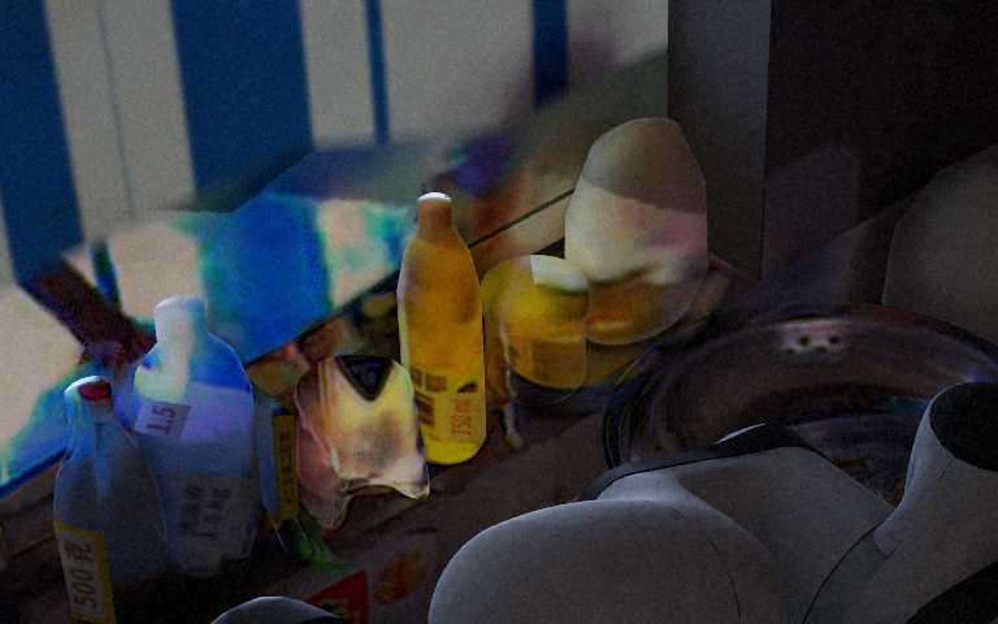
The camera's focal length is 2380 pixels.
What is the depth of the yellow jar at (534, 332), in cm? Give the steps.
Actual span ≈ 12.8 cm
Endpoints: (534, 254), (534, 405)
Span in the image = 405 − 254 = 151 px
Depth = focal length × actual span ÷ span in the image = 2380 × 12.8 ÷ 151 = 201.7 cm
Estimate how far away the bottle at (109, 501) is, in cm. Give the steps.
Actual span ≈ 7.9 cm
Endpoints: (53, 512), (159, 493)
Span in the image = √((159 − 53)² + (512 − 493)²) = 108 px
Depth = focal length × actual span ÷ span in the image = 2380 × 7.9 ÷ 108 = 174.1 cm
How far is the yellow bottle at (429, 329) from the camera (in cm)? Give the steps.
Actual span ≈ 6.6 cm
Endpoints: (399, 331), (481, 326)
Span in the image = √((481 − 399)² + (331 − 326)²) = 82 px
Depth = focal length × actual span ÷ span in the image = 2380 × 6.6 ÷ 82 = 191.6 cm
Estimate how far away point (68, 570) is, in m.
1.764
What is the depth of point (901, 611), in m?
1.204
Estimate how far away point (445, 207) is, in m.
1.831
